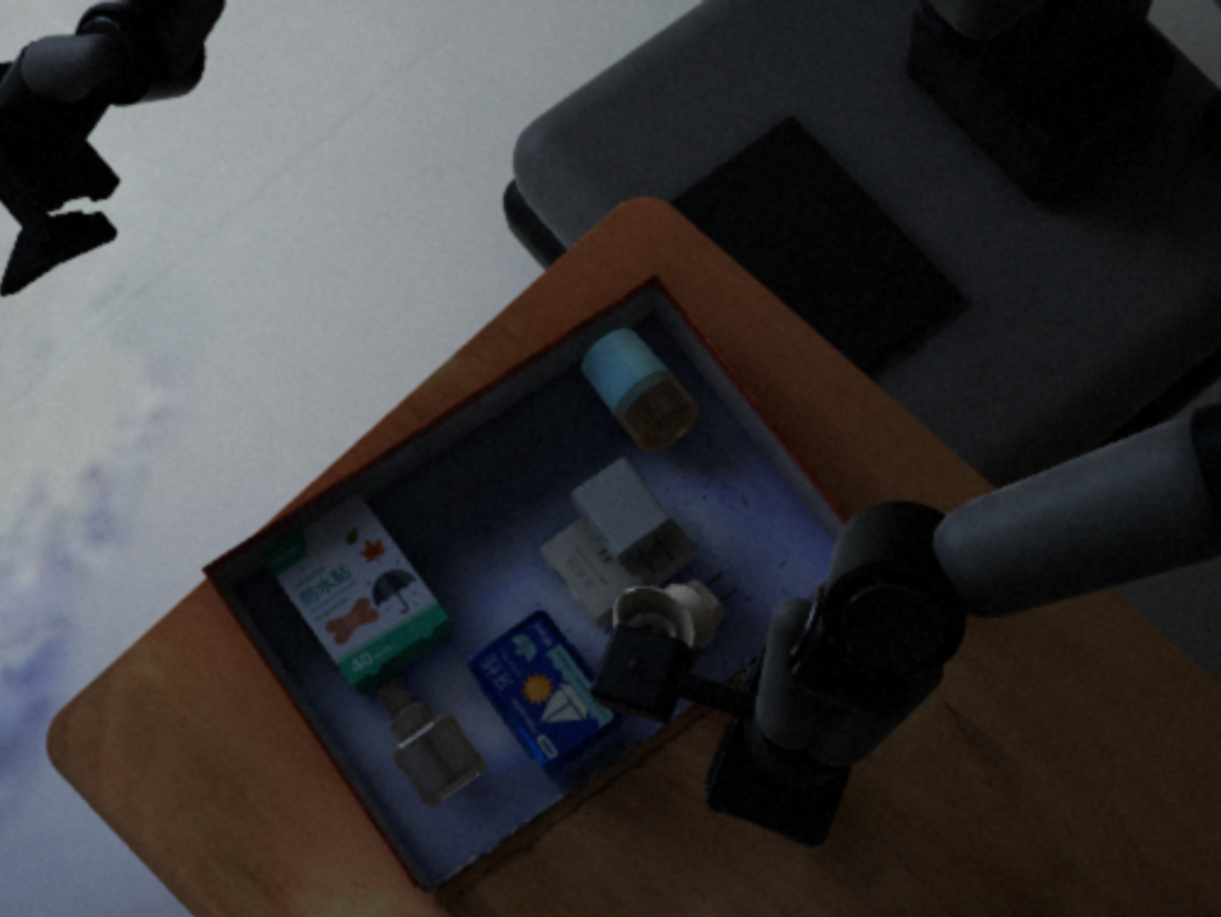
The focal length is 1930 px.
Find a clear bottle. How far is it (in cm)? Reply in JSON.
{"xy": [426, 738], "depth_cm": 109.4}
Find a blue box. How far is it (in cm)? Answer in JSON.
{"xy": [546, 713], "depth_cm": 109.6}
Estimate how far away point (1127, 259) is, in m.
1.438
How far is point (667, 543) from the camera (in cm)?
113.7
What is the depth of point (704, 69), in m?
1.487
